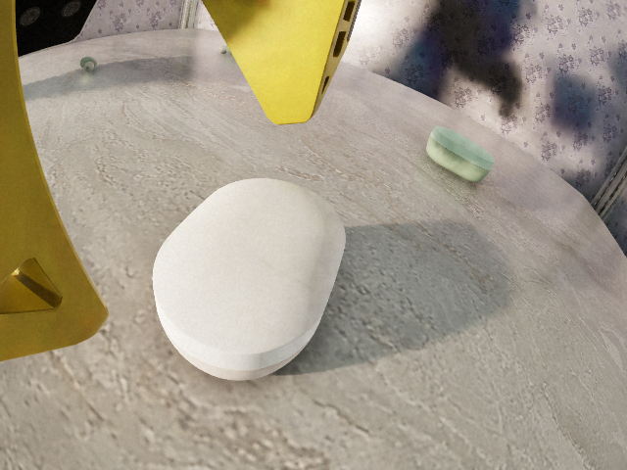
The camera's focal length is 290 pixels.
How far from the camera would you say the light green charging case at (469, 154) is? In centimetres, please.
19.4 cm.

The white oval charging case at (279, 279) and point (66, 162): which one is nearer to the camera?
The white oval charging case at (279, 279).

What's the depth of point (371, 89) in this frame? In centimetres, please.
38.1 cm.

